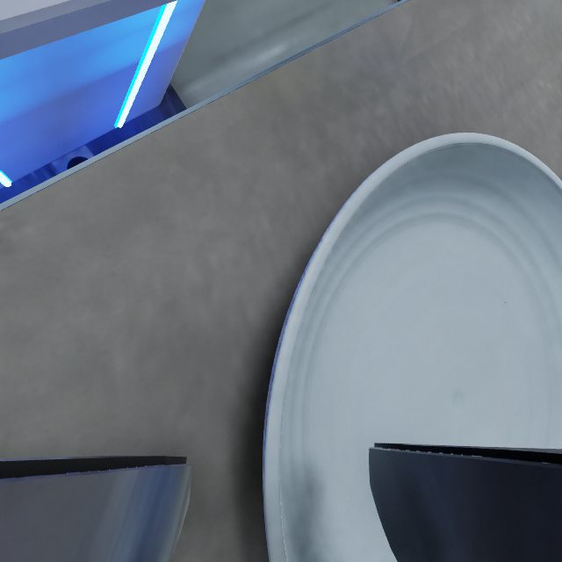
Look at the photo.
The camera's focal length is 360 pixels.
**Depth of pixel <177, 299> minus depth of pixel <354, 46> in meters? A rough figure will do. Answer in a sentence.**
That's about -0.04 metres.

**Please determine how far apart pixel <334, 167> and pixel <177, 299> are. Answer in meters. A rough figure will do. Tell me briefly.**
Around 0.07 metres.

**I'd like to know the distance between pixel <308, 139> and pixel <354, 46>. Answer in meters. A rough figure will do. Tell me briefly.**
Somewhere around 0.05 metres.

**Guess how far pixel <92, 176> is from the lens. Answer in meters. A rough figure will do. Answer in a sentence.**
That's 0.09 metres.

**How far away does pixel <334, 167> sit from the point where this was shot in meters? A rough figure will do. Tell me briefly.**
Depth: 0.13 metres.

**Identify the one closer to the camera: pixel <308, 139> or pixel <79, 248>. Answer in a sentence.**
The nearer one is pixel <79, 248>.

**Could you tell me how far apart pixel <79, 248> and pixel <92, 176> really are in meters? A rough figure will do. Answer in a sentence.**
The distance is about 0.02 metres.

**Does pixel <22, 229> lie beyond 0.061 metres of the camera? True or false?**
True.

